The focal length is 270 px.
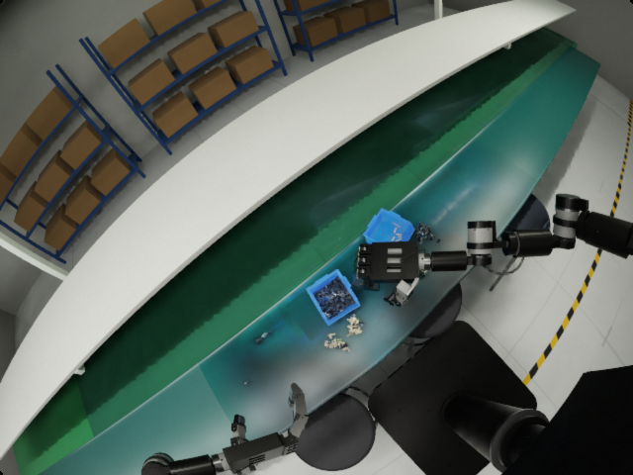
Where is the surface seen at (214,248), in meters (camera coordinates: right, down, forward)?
(-0.436, 0.048, 1.097)

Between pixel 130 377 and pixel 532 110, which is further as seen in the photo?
pixel 532 110

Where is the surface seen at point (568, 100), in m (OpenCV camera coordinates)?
(1.587, -0.864, 1.017)

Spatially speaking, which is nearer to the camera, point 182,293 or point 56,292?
point 56,292

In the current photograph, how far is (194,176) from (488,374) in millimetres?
1309

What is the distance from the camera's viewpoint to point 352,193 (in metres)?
1.06

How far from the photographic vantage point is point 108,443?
0.74 metres

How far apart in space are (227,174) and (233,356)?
23.98 inches

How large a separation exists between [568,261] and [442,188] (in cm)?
133.6

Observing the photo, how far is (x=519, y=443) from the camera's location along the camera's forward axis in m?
0.32

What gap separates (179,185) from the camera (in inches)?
26.91

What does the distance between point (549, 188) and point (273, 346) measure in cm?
222.9

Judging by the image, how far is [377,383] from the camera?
4.346 feet

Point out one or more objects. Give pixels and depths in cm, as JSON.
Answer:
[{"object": "blue bin", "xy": [390, 220], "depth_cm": 91.5}, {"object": "green conveyor belt", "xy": [268, 233], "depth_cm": 106.6}]

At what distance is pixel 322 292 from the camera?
0.87 m

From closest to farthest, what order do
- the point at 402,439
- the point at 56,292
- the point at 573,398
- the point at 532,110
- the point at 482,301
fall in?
the point at 573,398 < the point at 56,292 < the point at 402,439 < the point at 532,110 < the point at 482,301

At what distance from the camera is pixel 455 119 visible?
1128mm

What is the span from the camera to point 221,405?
2.530 feet
